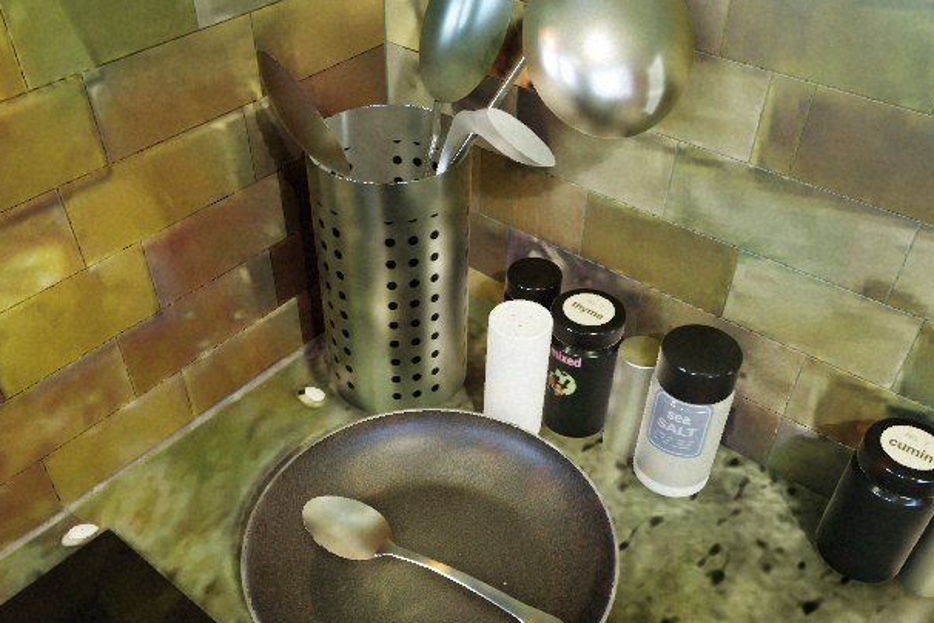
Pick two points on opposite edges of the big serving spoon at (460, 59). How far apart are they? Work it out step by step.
True size ≈ 4.3 cm
Edges: (419, 46), (488, 69)
Size in the image = √((488 − 419)² + (69 − 46)²) = 73 px
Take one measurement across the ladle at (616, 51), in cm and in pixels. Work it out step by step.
True size ≈ 8.5 cm
Edges: (524, 15), (688, 79)
Size in the image = √((688 − 524)² + (79 − 15)²) = 176 px
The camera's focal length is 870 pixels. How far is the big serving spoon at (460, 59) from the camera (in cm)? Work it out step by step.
Depth = focal length × true size ÷ size in the image = 870 × 4.3 ÷ 73 = 51.2 cm
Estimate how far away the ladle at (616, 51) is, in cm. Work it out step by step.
Depth = focal length × true size ÷ size in the image = 870 × 8.5 ÷ 176 = 42.0 cm
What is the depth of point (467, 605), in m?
0.476
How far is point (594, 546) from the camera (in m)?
0.487
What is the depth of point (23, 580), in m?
0.495
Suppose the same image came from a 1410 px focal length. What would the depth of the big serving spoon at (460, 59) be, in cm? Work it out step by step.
Depth = focal length × true size ÷ size in the image = 1410 × 4.3 ÷ 73 = 83.1 cm
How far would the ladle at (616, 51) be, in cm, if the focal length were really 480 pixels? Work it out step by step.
Depth = focal length × true size ÷ size in the image = 480 × 8.5 ÷ 176 = 23.2 cm
